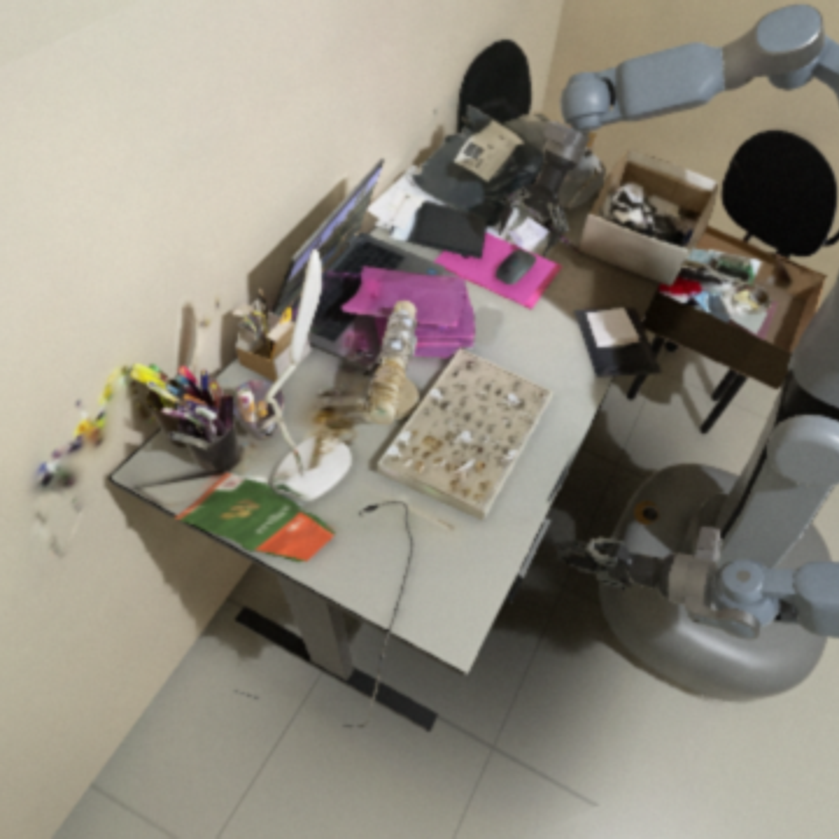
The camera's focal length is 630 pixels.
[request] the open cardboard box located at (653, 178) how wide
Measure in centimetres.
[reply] about 25.2 cm
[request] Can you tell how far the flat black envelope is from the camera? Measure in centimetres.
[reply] about 126.0 cm
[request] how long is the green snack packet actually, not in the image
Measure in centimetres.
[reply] about 20.5 cm
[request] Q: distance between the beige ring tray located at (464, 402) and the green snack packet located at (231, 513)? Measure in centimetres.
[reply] about 41.3 cm
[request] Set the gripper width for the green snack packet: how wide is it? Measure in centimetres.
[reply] about 9.6 cm
